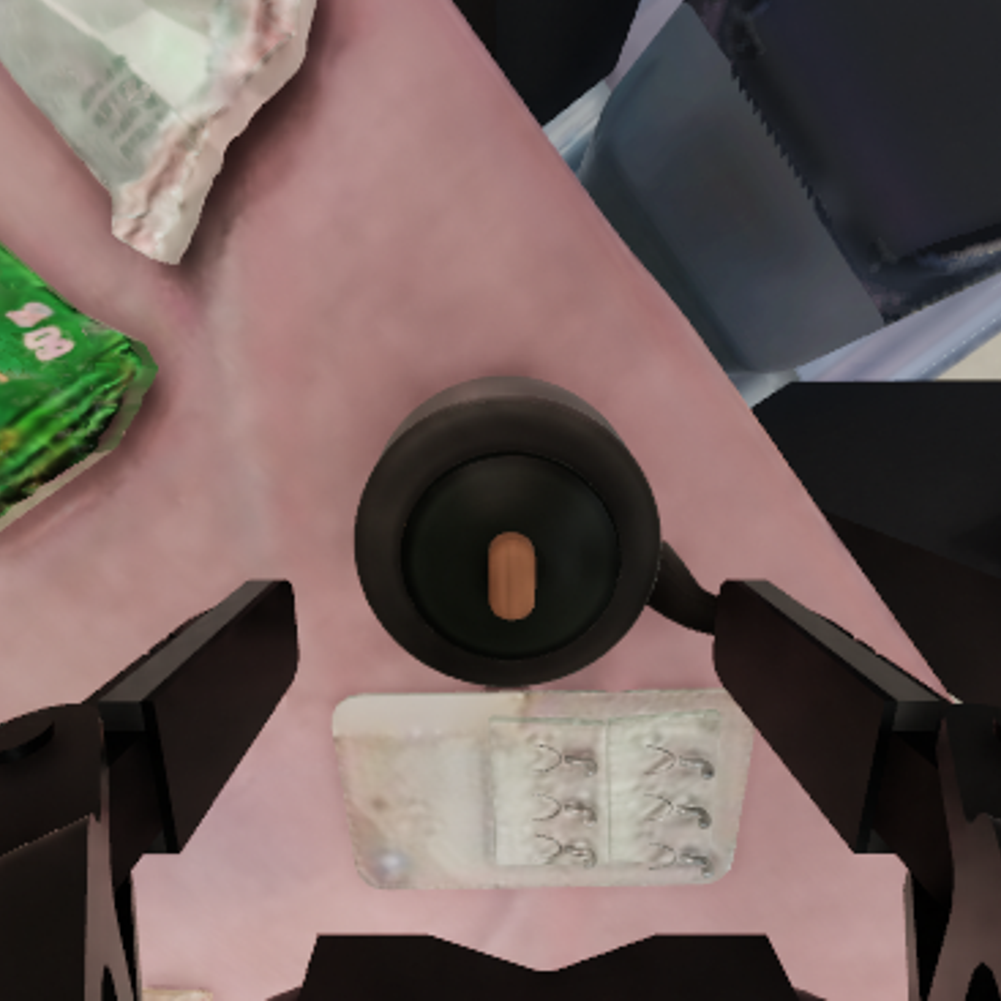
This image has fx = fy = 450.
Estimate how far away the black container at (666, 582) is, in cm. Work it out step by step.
Physical size ~ 9.1 cm
Opposite edges: (476, 379), (563, 676)
Size in the image = sqrt((563 - 476)**2 + (676 - 379)**2) = 309 px
Depth = focal length * physical size / size in the image = 450 * 9.1 / 309 = 13.3 cm
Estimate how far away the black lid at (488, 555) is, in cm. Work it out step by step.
Physical size ~ 5.9 cm
Opposite edges: (400, 555), (621, 555)
Size in the image = 621 - 400 = 221 px
Depth = focal length * physical size / size in the image = 450 * 5.9 / 221 = 12.0 cm
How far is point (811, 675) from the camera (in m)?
0.06
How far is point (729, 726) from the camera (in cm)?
19.3
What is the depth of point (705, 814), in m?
0.19
